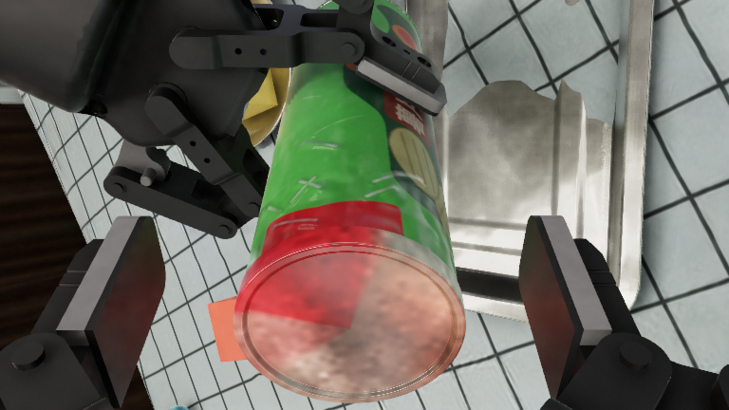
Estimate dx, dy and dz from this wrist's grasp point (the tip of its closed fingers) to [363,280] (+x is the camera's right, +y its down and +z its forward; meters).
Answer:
(0.005, 0.015, 0.022)

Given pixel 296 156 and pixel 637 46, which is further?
pixel 637 46

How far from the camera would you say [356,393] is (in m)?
0.206

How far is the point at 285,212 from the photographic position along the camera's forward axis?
189 mm

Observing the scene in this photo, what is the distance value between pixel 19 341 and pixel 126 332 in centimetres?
2.3

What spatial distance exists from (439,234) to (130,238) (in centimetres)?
9.3

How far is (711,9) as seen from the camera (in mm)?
321

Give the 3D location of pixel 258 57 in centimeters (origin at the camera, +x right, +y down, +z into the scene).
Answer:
(-3.8, -5.3, 22.8)

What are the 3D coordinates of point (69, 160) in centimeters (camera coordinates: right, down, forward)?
(-33.7, -5.0, 72.6)

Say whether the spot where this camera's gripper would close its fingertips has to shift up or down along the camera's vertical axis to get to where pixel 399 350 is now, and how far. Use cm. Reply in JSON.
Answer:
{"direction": "down", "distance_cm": 3.8}

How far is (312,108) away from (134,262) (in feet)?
0.383

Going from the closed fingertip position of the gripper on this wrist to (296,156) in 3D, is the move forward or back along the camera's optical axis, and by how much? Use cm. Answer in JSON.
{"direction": "forward", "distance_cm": 5.9}

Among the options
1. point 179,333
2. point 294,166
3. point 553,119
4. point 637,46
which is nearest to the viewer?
point 294,166

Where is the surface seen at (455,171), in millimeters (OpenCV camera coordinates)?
(60, -22, 423)

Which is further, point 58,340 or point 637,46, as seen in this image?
point 637,46

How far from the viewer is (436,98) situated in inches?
9.63

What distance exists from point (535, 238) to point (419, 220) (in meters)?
0.053

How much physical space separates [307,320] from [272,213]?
3.4 centimetres

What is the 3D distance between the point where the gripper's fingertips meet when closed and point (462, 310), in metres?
0.049

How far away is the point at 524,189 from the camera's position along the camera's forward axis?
15.54 inches

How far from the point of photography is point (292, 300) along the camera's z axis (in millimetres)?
181

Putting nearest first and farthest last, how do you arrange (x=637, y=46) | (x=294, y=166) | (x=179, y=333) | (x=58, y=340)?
(x=58, y=340)
(x=294, y=166)
(x=637, y=46)
(x=179, y=333)

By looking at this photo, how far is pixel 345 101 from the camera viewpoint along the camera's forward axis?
232 millimetres

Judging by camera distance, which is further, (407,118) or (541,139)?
(541,139)

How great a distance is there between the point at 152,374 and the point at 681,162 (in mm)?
558

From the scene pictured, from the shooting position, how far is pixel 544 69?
0.378m

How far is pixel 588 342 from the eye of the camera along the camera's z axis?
11.4 cm
